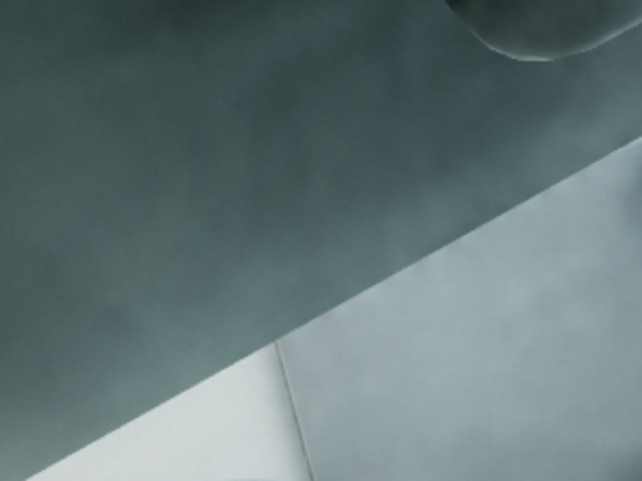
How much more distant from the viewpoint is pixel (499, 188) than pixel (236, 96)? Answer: 9.9 cm
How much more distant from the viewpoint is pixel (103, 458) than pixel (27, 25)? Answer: 22.4 cm
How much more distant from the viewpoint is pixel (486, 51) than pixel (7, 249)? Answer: 3.3 cm
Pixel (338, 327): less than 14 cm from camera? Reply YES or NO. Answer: NO
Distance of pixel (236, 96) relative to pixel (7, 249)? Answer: 3.5 cm
